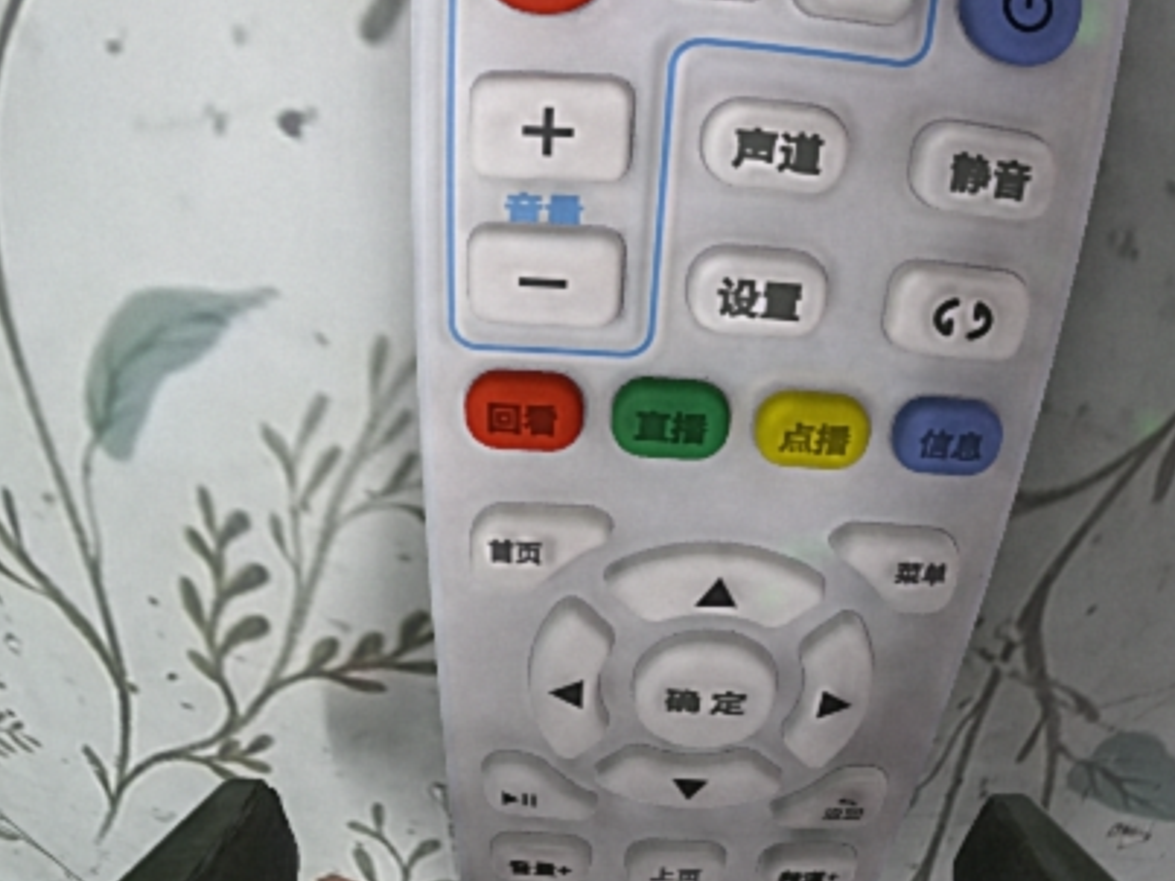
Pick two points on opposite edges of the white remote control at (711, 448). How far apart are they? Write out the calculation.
Actual size ≈ 4.7 cm
Edges: (420, 434), (1023, 463)
Apparent size = sqrt((1023 - 420)^2 + (463 - 434)^2) = 604 px
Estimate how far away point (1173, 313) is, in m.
0.08
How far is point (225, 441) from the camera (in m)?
0.09
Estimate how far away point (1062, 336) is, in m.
0.09
